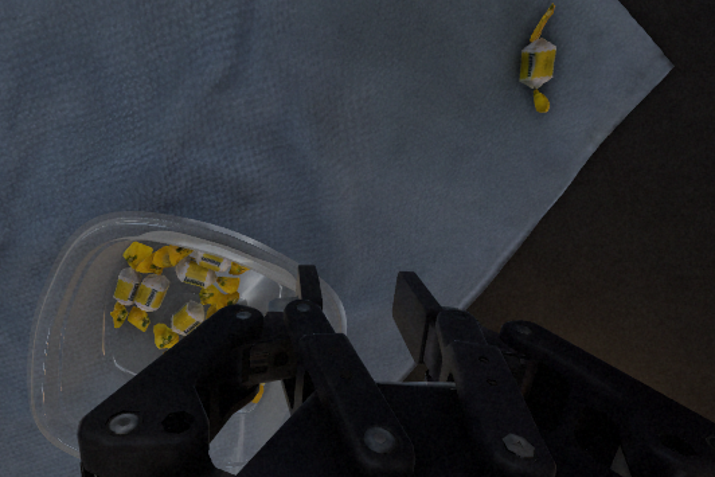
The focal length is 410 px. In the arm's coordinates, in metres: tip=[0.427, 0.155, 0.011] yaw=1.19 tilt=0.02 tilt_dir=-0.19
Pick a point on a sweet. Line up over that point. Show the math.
Sweet: pixel (157, 292)
Where the gripper would land: (332, 222)
Error right in the picture ≈ -0.108 m
Error up in the picture ≈ -0.050 m
Picture right, in the arm's axes = (cos(yaw), sin(yaw)) = (cos(1.19), sin(1.19)) = (0.372, 0.928)
Picture up, in the arm's axes = (-sin(yaw), cos(yaw)) = (-0.928, 0.372)
Move = error right × picture right + error up × picture up = -0.108 × (0.372, 0.928) + (-0.050) × (-0.928, 0.372) = (0.006, -0.119) m
Goal = tip + move = (0.427, 0.155) + (0.006, -0.119) = (0.433, 0.036) m
Length of the move = √(0.006² + (-0.119)²) = 0.119 m
Already lined up (within 0.02 m)? 0.119 ≥ 0.02, so no
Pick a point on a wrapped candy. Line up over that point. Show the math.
Wrapped candy: pixel (127, 278)
Where the gripper would land: (332, 222)
Error right in the picture ≈ -0.128 m
Error up in the picture ≈ -0.041 m
Picture right, in the arm's axes = (cos(yaw), sin(yaw)) = (cos(1.19), sin(1.19)) = (0.372, 0.928)
Picture up, in the arm's axes = (-sin(yaw), cos(yaw)) = (-0.928, 0.372)
Move = error right × picture right + error up × picture up = -0.128 × (0.372, 0.928) + (-0.041) × (-0.928, 0.372) = (-0.010, -0.134) m
Goal = tip + move = (0.427, 0.155) + (-0.010, -0.134) = (0.417, 0.021) m
Length of the move = √((-0.010)² + (-0.134)²) = 0.134 m
Already lined up (within 0.02 m)? 0.134 ≥ 0.02, so no
